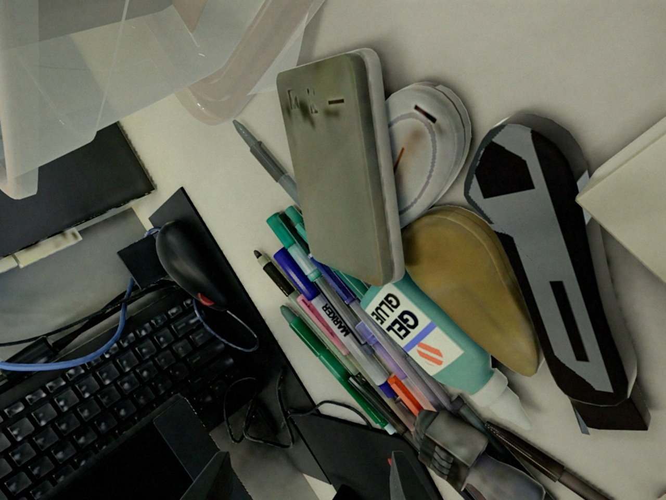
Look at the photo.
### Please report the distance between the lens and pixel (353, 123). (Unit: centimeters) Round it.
18 centimeters

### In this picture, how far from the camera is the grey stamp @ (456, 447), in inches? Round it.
10 inches

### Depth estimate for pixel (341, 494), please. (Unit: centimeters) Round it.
44 centimeters

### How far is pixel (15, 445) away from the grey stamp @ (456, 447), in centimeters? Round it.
37 centimeters

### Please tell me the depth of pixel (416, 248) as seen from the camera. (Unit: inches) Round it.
8 inches

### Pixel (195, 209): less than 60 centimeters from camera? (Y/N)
Y

